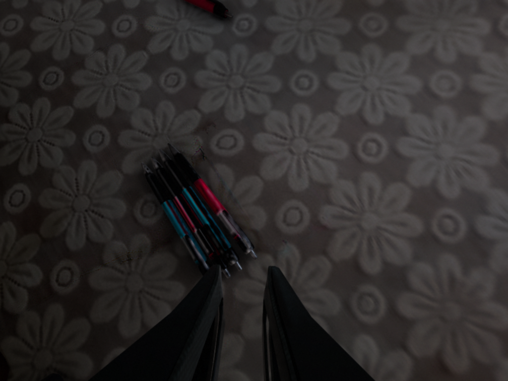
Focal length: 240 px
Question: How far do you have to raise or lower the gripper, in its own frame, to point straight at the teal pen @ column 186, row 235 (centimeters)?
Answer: Down by 5.7 cm.

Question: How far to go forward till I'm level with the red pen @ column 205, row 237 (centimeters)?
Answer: 10.9 cm.

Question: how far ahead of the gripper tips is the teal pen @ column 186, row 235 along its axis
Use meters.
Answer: 0.109 m.

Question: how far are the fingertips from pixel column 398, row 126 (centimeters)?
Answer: 22.8 cm.

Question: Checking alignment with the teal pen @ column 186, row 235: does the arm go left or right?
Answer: Left.

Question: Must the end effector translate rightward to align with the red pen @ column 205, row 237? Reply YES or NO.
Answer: NO.

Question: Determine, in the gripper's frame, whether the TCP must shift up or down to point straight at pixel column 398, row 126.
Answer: Up.

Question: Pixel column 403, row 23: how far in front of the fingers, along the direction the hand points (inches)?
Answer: 9.5 in.

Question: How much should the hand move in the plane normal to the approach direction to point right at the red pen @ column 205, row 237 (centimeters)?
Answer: Left by 3.9 cm; down by 5.9 cm.

